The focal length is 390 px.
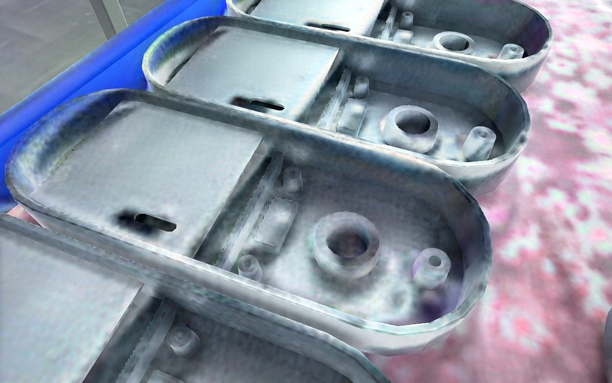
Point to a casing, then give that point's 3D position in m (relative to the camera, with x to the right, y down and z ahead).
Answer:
(382, 97), at (0.038, -0.047, 0.195)

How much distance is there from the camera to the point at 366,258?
130mm

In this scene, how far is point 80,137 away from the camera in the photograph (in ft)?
0.571

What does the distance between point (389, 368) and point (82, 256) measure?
0.103 meters

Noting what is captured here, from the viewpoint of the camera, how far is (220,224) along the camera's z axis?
0.150 meters

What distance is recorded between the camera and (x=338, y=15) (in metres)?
0.209

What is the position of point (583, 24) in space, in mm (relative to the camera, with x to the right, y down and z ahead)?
(170, -102, 239)

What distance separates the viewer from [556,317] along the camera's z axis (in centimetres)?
12.9

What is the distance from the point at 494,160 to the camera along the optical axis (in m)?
0.139

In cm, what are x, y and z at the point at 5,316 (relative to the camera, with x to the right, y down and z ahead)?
(-8.6, 3.6, 11.1)

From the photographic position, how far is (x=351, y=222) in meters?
0.142

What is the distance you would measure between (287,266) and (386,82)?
110 mm

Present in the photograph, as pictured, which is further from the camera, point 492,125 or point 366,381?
point 492,125

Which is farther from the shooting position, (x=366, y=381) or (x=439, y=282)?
(x=439, y=282)

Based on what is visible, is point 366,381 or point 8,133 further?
point 8,133

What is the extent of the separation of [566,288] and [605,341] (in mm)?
20

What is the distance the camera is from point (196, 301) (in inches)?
4.55

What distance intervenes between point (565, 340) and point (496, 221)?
4.6cm
